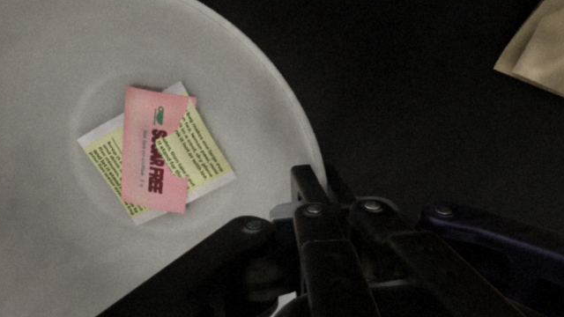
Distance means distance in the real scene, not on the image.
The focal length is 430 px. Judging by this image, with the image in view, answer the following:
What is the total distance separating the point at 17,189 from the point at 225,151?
108 millimetres

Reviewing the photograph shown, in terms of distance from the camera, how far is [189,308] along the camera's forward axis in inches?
3.47

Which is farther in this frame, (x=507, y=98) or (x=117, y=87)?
(x=507, y=98)

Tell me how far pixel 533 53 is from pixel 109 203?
0.22 m

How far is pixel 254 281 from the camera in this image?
118mm

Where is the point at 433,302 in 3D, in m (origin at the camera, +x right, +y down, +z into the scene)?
(0.029, 0.028, 0.086)

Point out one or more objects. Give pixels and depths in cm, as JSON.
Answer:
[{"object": "yellow paper packet", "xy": [195, 160], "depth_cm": 20.9}, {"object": "pink sweetener packet", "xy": [141, 188], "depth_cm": 21.4}]

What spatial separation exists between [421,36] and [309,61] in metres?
0.05

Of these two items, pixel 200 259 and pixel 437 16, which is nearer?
pixel 200 259

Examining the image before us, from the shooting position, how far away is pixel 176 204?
8.52 inches

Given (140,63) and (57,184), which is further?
(57,184)

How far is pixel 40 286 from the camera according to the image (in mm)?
203

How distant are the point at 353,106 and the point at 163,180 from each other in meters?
0.10

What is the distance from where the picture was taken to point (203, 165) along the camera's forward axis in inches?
8.28

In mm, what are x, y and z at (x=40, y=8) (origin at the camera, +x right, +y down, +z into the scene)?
(-93, -58, 158)

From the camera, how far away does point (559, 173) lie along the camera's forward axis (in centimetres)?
23.6

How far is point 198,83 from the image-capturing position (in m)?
0.20

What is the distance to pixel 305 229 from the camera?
0.12 metres
